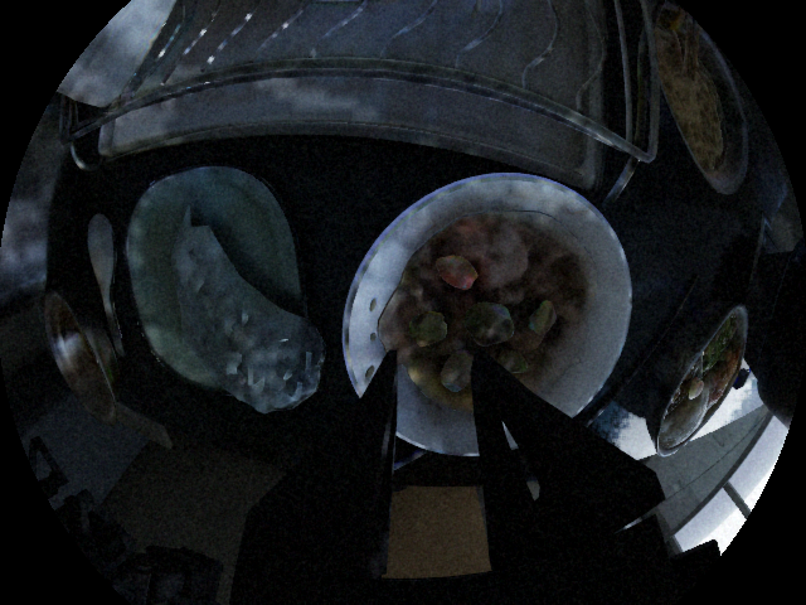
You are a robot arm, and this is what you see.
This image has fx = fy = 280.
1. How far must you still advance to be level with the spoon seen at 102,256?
around 8 centimetres
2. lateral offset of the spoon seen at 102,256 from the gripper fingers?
left by 31 centimetres
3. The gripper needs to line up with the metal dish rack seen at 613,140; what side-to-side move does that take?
right by 8 centimetres
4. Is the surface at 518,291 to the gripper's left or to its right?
right
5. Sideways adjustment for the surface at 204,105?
left by 15 centimetres
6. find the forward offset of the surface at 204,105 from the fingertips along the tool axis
around 11 centimetres
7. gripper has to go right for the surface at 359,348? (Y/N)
N
